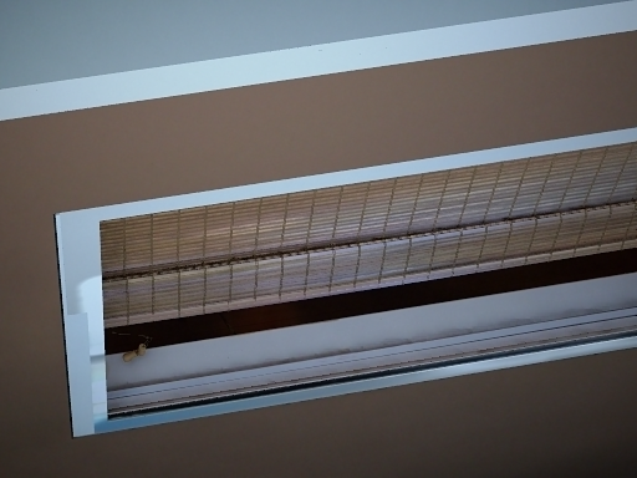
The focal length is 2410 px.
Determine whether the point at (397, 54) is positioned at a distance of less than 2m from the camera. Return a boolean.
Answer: False
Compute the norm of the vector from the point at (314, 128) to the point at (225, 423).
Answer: 1.35m
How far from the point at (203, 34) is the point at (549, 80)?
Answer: 0.62m
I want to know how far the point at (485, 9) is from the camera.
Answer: 3.75m
